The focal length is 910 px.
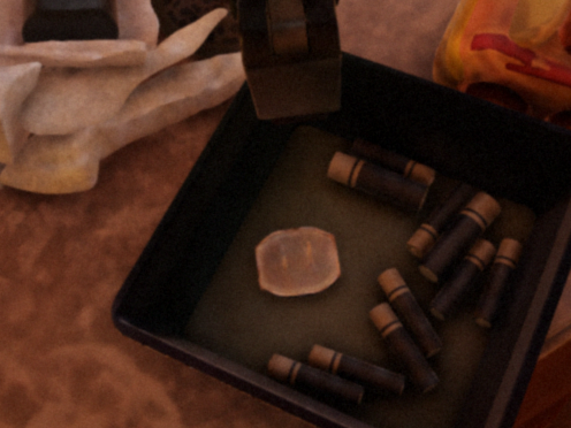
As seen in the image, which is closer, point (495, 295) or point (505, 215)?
point (495, 295)

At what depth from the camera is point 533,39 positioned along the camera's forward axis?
0.428 meters

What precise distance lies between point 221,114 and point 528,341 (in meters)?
0.207

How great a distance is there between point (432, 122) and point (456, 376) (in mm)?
123

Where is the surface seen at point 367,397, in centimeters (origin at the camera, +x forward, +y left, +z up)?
(41.6, -3.7, -8.3)

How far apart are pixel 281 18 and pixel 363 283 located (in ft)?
0.729

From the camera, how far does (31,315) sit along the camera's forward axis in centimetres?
44.7

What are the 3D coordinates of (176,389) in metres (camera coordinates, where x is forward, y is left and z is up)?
(0.426, 0.051, -0.082)

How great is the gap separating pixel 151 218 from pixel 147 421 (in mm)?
104

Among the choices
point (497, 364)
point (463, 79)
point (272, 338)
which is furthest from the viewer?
point (463, 79)

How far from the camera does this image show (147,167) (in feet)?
1.576

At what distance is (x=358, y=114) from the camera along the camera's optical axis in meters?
0.464

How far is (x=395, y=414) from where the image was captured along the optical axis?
1.351ft

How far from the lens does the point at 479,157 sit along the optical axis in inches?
17.62

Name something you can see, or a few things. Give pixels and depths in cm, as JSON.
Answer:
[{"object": "battery", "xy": [413, 198], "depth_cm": 44.5}]

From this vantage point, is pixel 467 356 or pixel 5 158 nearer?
pixel 467 356

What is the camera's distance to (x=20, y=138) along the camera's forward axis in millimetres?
472

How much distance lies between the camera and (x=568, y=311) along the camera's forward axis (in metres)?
0.432
